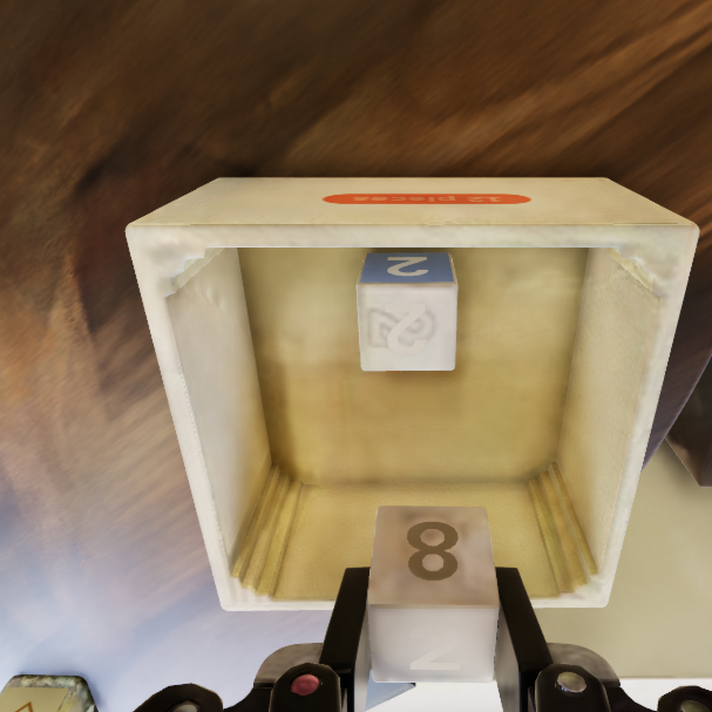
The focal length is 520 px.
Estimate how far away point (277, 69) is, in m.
0.16
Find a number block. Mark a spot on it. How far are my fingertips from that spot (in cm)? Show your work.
Where the fingertips would meet: at (430, 602), depth ~ 13.4 cm
Number block: at (407, 298), depth ~ 15.0 cm
Ahead = object depth - fingertip depth = 15.0 - 13.4 = 1.6 cm
Right of the fingertips ~ -0.6 cm
Down from the fingertips ~ -8.0 cm
Straight-line distance = sqrt(ahead**2 + right**2 + down**2) = sqrt(1.6**2 + (-0.6)**2 + (-8.0)**2) = 8.2 cm
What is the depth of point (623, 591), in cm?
77.3
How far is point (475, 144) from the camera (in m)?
0.17
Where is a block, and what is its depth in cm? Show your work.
Pixel: (418, 546)
Opposite edges: (367, 593), (498, 595)
Span in the image = sqrt((498 - 367)**2 + (595 - 593)**2) = 131 px
Actual span ~ 2.9 cm
Distance from the camera = focal length * actual span / span in the image = 520 * 2.9 / 131 = 11.5 cm
